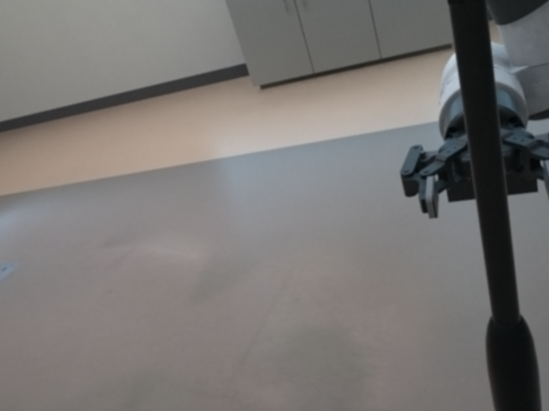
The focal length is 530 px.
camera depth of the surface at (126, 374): 1.35 metres
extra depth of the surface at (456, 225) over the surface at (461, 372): 0.43 metres
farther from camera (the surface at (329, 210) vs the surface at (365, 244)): the surface at (329, 210)
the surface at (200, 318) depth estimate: 1.46 metres
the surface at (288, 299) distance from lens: 1.42 metres
